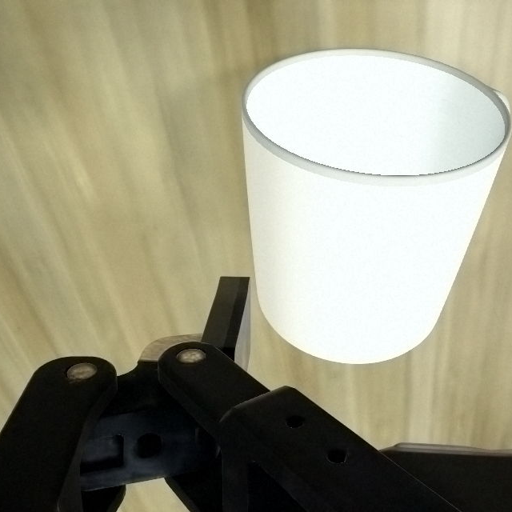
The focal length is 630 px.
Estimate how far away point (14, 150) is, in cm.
20.8
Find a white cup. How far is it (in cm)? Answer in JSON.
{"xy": [338, 276], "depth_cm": 16.9}
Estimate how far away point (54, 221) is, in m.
0.228
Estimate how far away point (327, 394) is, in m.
0.320
